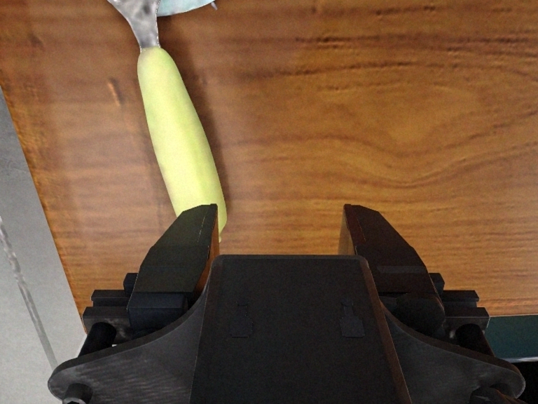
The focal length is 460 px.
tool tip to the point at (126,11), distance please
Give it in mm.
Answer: 95 mm
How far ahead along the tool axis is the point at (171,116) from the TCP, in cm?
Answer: 4.0 cm
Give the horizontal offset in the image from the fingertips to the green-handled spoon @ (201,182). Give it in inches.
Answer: 1.3 in left
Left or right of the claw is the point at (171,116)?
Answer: left
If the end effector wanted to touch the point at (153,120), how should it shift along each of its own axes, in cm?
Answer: 4.9 cm left / 2.2 cm up / 4.0 cm forward
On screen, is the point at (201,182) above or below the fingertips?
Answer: above
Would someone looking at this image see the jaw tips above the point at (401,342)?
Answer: yes
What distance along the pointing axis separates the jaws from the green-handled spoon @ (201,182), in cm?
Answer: 4.1 cm
